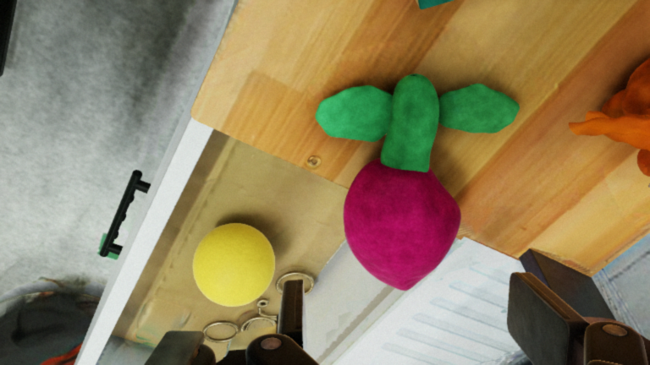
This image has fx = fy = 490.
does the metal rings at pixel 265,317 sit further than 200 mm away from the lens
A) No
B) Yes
B
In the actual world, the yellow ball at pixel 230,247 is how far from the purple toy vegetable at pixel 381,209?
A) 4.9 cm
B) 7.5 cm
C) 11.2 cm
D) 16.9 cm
D
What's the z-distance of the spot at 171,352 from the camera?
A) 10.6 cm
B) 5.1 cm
A
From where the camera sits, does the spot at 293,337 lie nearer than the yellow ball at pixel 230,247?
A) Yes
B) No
A
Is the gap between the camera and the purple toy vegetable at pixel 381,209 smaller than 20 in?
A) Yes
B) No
A
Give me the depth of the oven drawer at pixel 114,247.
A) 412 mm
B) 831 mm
B
